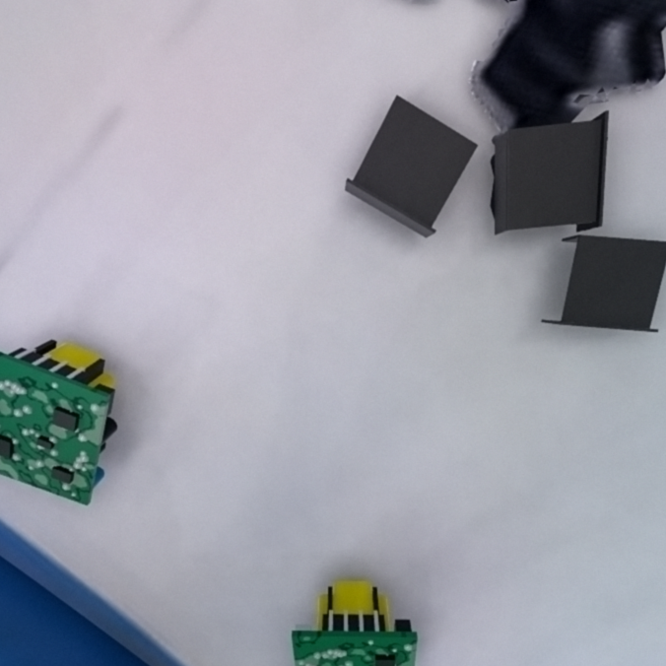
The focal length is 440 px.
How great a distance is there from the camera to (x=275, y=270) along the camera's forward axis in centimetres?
11.9

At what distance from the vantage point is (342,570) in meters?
0.125

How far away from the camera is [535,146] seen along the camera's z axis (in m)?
0.105

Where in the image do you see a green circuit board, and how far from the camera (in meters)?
(40,432), 0.100 meters

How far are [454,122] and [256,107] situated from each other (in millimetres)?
48

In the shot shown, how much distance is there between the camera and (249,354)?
0.120m

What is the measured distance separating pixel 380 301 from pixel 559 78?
6.2cm

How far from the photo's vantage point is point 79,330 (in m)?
0.118

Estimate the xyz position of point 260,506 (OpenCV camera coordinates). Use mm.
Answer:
(-22, 52, 123)

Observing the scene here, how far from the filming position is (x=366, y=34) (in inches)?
4.51

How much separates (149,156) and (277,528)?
10.6 centimetres

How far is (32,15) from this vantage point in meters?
0.111

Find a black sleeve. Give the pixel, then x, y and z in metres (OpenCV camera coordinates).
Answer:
(612, 271), at (0.064, -0.013, 0.107)

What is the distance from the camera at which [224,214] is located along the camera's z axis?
117 millimetres

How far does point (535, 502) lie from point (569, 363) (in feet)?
0.137

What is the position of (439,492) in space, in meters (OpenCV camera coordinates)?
(0.031, 0.048, 0.124)
